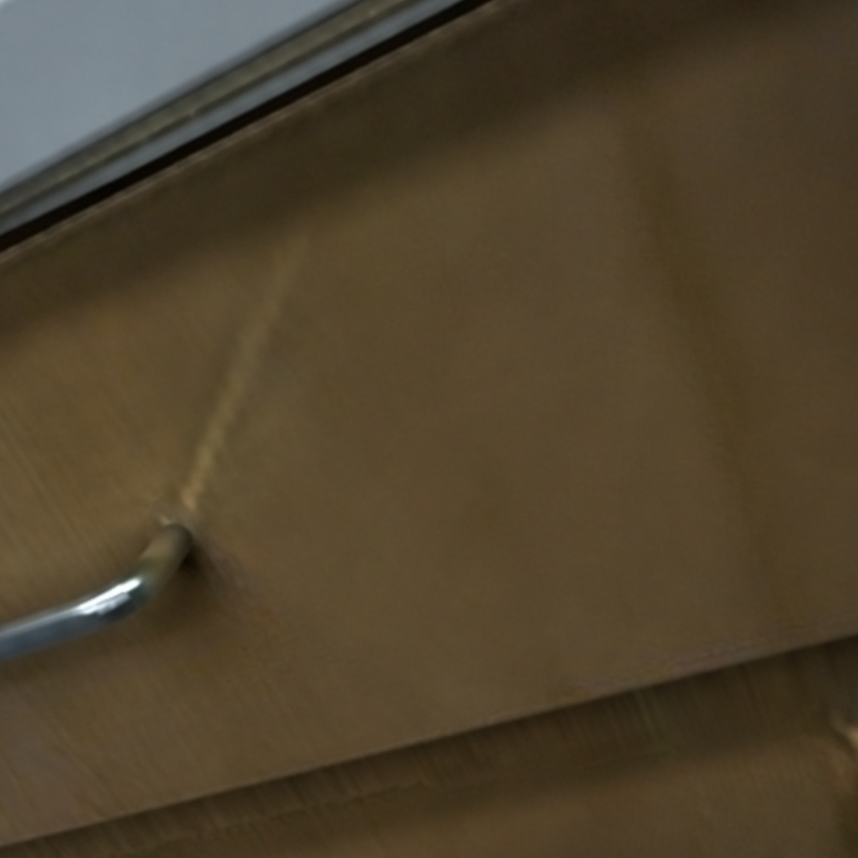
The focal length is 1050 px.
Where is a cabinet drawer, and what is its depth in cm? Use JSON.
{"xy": [733, 325], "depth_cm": 20.5}
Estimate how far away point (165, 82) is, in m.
0.19
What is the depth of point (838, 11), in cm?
17.5
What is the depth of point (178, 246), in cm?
21.6
